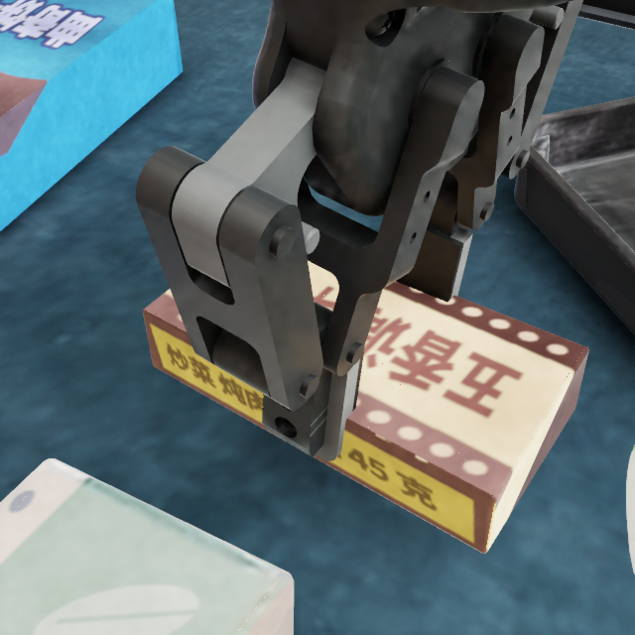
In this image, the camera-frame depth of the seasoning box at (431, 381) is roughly 23 cm.
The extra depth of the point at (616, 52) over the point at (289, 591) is 29 cm.
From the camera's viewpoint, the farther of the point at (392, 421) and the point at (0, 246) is the point at (0, 246).
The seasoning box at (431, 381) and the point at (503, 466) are 3 cm apart.
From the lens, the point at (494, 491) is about 20 cm away.
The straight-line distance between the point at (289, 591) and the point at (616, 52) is 40 cm.
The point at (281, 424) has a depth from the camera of 22 cm.
